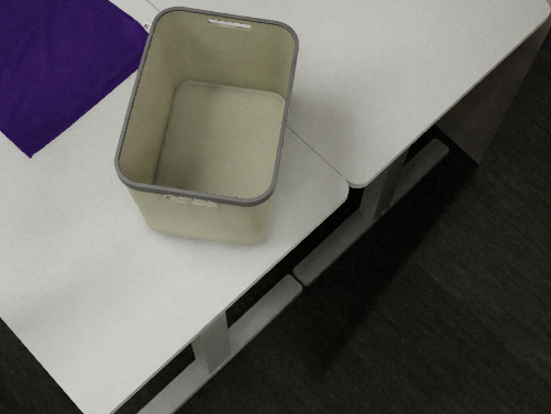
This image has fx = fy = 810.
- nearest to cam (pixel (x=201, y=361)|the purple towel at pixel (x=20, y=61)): purple towel at pixel (x=20, y=61)
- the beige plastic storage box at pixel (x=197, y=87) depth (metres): 1.55
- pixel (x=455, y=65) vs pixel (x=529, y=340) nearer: pixel (x=455, y=65)
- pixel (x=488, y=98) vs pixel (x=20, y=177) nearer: pixel (x=20, y=177)
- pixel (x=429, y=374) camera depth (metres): 2.08
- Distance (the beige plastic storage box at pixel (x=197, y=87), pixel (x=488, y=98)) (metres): 0.86
